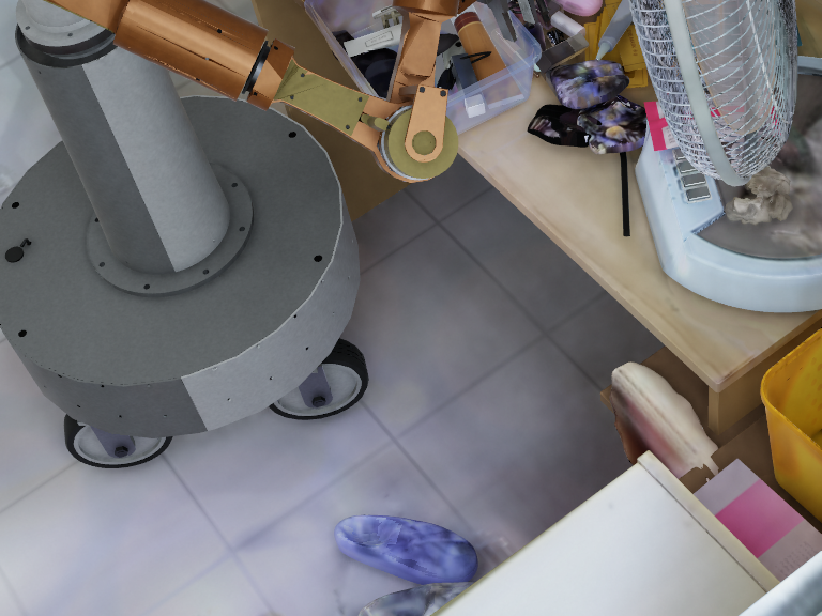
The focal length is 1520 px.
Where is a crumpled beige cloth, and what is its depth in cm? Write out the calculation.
Location: (769, 181)
Opposite edges: (744, 224), (787, 177)
Span in the image = sqrt((787 - 744)^2 + (224 - 177)^2) = 64 px
True span: about 6.5 cm
Depth = focal length * true span / span in the image = 1520 * 6.5 / 64 = 154.4 cm
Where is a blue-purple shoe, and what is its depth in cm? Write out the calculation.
Location: (360, 540)
Opposite edges: (337, 524), (477, 571)
Span in the image = sqrt((477 - 337)^2 + (571 - 524)^2) = 148 px
True span: about 21.8 cm
Depth = focal length * true span / span in the image = 1520 * 21.8 / 148 = 223.9 cm
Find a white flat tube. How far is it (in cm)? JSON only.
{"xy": [384, 37], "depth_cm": 180.3}
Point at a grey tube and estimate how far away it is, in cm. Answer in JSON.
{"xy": [614, 29], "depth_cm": 174.7}
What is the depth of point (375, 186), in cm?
259.8
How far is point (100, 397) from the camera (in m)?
2.123
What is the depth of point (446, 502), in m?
2.280
